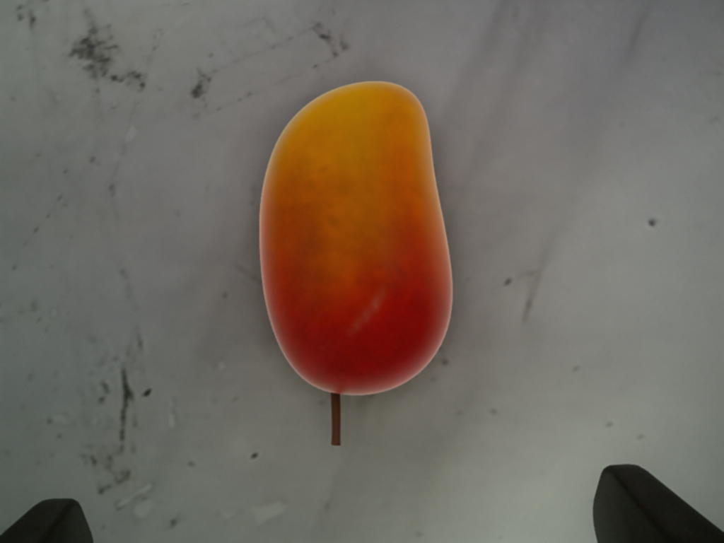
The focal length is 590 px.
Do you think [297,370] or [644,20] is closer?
[297,370]

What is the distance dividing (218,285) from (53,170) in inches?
2.51

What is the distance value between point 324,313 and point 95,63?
0.396ft

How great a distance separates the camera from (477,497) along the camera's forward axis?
0.558ft

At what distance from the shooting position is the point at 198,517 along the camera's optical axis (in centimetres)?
17.0

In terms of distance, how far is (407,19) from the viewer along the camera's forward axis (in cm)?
19.0

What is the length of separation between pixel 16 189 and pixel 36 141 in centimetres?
1.6

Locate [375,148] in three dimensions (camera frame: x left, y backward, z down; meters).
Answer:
(-0.003, -0.139, -0.029)

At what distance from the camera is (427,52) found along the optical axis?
0.617 feet

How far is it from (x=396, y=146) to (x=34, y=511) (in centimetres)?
10.2

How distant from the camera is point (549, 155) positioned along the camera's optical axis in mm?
183

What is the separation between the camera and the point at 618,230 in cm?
18.0

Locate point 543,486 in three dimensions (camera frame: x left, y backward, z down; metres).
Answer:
(-0.052, -0.170, 0.062)

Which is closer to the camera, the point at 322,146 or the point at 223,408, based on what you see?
the point at 322,146

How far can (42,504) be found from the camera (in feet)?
0.296

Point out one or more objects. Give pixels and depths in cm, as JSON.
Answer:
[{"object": "red orange fake fruit", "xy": [367, 317], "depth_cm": 13.3}]

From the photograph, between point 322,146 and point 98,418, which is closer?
point 322,146

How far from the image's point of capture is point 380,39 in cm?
18.9
